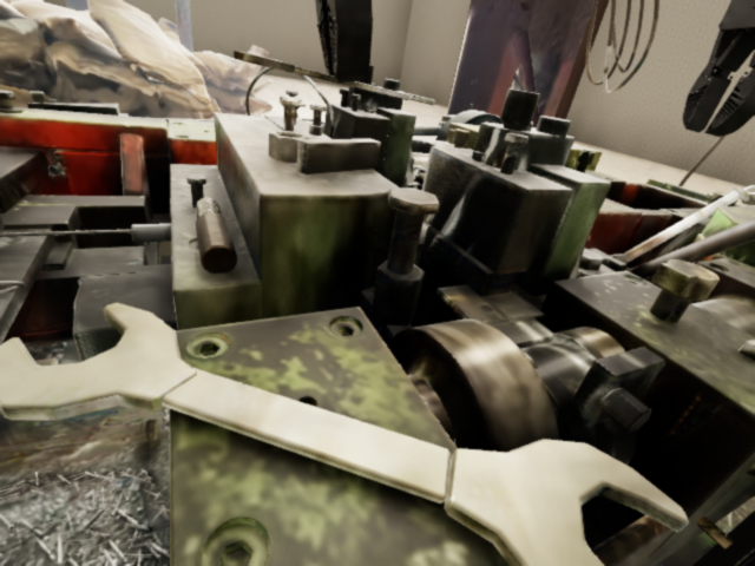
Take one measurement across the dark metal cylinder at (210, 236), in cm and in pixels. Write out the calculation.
True span ≈ 2.1 cm
Edge pixels: (197, 239), (229, 232)
Span in pixels = √((229 − 197)² + (239 − 232)²) = 33 px
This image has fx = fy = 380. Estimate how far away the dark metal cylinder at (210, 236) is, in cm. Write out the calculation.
Depth = focal length × true span / span in pixels = 380 × 2.1 / 33 = 24.2 cm
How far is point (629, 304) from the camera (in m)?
0.261
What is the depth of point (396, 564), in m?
0.103
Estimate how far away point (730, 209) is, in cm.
43.8
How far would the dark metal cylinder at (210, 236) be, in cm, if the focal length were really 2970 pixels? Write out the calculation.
Depth = focal length × true span / span in pixels = 2970 × 2.1 / 33 = 189.0 cm
